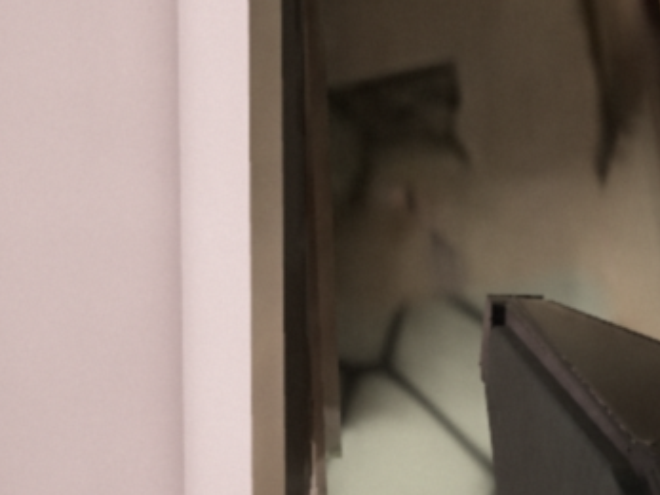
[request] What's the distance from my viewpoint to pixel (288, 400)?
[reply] 6.0 in
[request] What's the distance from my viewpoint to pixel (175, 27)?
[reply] 4.7 in
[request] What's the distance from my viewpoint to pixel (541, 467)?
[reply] 2.8 in
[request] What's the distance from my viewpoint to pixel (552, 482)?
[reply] 2.7 in
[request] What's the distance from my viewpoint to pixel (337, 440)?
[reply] 8.0 in
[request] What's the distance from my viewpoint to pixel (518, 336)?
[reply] 3.2 in
